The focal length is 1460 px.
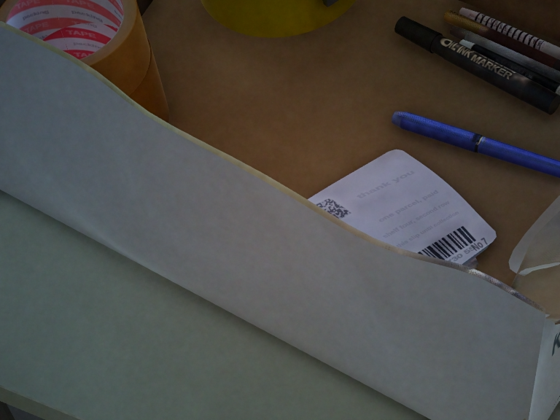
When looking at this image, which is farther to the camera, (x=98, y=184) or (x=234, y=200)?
(x=98, y=184)

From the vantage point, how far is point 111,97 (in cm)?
80.4

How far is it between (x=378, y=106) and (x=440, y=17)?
0.306 feet

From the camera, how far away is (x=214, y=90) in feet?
3.402

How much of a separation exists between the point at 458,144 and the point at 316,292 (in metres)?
0.197

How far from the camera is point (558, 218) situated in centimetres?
83.8

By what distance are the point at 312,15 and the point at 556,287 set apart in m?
0.299

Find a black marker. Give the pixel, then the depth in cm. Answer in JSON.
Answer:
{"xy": [454, 56], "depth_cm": 100.6}

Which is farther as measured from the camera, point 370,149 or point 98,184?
point 370,149

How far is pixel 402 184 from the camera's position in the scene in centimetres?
95.0

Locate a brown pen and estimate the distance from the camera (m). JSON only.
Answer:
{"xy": [470, 23], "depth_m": 1.028}

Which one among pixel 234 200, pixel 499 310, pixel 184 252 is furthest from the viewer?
pixel 184 252

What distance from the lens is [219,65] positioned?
1.051 meters

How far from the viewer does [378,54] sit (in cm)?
103.8

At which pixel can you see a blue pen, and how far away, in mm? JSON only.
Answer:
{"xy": [506, 152], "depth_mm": 955}

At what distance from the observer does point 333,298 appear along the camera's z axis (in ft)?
2.664

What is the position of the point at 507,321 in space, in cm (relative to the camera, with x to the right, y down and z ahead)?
(11.3, 5.5, 72.3)

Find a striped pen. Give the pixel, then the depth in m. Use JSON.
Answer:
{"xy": [548, 48], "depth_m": 1.005}

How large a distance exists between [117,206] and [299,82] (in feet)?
0.693

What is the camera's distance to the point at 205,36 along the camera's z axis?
1.071m

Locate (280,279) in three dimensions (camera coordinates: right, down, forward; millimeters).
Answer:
(0, 40, 841)
